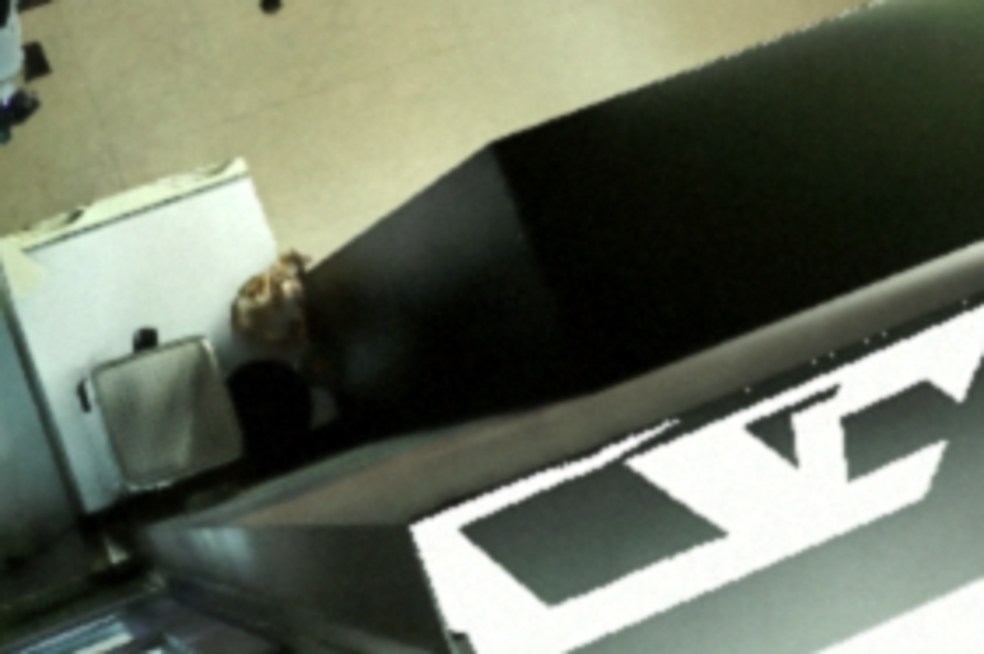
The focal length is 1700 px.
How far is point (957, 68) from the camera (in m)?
2.108
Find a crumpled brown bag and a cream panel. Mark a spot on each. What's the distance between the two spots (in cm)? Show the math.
Crumpled brown bag: at (281, 302), depth ≈ 301.4 cm
Cream panel: at (85, 218), depth ≈ 304.6 cm
Difference across the image ≈ 38.1 cm
Depth difference = 304.6 − 301.4 = 3.2 cm
Straight-line distance = √(difference across the image² + depth difference²) = √(38.1² + 3.2²) = 38.2 cm
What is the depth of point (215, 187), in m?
3.106
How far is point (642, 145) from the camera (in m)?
2.015
